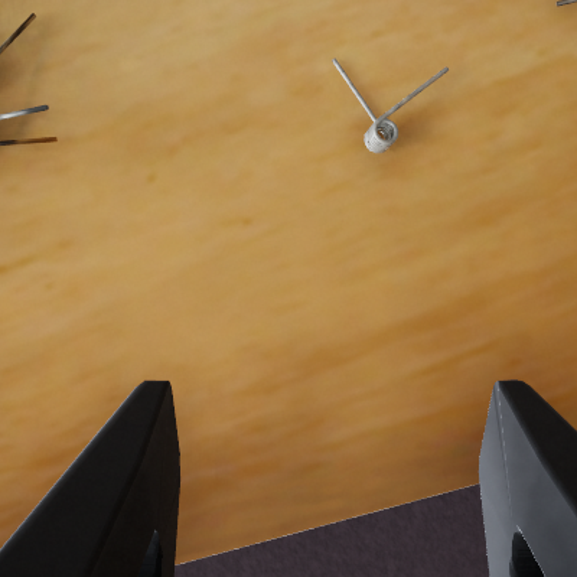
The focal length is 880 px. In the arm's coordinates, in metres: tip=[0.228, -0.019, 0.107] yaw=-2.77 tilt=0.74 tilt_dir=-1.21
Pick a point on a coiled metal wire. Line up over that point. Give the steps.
Coiled metal wire: at (393, 134)
Spot straight below the gripper: (319, 400)
Offset right in the picture ≈ 0.011 m
Offset up in the picture ≈ 0.040 m
Picture right, in the arm's axes = (cos(yaw), sin(yaw)) = (cos(-2.77), sin(-2.77)) = (-0.932, -0.363)
Picture up, in the arm's axes = (-sin(yaw), cos(yaw)) = (0.363, -0.932)
Move = offset right × picture right + offset up × picture up = 0.011 × (-0.932, -0.363) + 0.040 × (0.363, -0.932) = (0.004, -0.041) m
Goal = tip + move = (0.228, -0.019) + (0.004, -0.041) = (0.232, -0.060) m
Distance to move = √(0.004² + (-0.041)²) = 0.041 m
Lined up already (within 0.02 m)? 0.041 ≥ 0.02, so no
